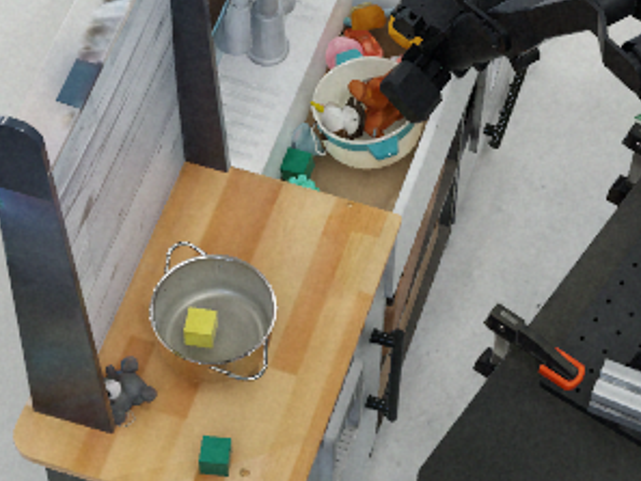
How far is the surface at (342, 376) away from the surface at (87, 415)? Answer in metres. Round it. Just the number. 0.3
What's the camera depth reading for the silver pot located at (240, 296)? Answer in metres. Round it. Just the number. 2.2
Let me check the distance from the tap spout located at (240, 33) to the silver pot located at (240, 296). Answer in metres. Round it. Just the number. 0.3
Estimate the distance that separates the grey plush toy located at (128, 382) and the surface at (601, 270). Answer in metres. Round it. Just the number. 0.5
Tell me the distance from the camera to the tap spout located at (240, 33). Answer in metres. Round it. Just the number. 2.2
